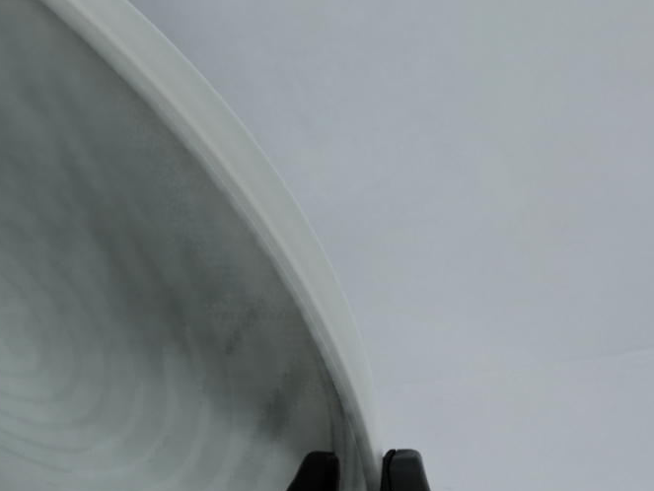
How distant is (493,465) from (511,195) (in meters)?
0.195

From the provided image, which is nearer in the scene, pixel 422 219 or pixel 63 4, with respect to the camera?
pixel 63 4

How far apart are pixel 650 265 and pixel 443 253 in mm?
84

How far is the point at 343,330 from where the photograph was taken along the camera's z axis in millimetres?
108

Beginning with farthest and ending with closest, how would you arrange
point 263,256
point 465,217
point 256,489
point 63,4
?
point 465,217 → point 256,489 → point 263,256 → point 63,4

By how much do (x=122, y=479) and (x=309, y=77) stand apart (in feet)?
0.581

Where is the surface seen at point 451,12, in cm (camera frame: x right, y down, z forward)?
(4.0, -7.5, 26.6)

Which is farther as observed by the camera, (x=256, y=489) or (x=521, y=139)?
(x=521, y=139)

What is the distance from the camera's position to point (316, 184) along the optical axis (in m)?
0.348

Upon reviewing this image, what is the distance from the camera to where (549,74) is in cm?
26.6

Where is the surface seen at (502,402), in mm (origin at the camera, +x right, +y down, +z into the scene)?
(86, 77, 400)

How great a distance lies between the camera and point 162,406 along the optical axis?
0.157 m

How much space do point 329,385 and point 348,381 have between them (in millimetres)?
30

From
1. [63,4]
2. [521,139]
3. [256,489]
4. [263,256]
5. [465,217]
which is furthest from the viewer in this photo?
[465,217]

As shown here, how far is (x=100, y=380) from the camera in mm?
161

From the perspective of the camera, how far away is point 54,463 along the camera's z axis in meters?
0.187

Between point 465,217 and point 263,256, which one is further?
point 465,217

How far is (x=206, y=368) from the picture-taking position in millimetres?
145

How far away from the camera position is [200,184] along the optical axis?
0.122 metres

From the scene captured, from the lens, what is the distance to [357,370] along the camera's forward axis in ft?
0.360

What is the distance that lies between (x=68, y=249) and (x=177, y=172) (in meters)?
0.032

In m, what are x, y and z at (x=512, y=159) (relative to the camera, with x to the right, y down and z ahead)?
(0.067, -0.031, 0.296)

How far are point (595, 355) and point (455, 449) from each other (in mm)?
126
